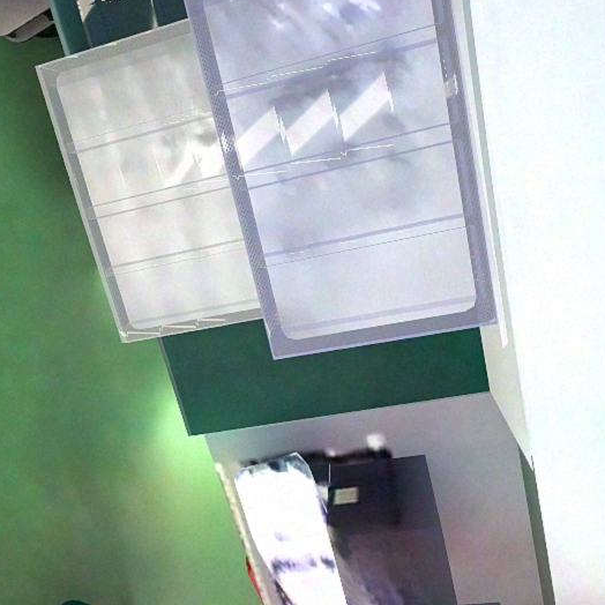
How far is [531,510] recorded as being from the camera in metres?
1.40

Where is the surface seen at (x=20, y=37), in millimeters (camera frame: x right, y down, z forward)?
(-902, -847, 1488)

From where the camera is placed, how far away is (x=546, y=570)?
4.512ft

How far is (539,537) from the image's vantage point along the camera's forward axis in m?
1.37

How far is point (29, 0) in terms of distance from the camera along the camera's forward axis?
1.38 metres

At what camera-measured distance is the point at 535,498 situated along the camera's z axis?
1.32 meters

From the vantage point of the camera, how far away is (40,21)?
146.7cm

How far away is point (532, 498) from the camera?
1346 mm

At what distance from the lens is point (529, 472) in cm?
131.9

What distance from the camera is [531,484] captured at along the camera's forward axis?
1322 millimetres
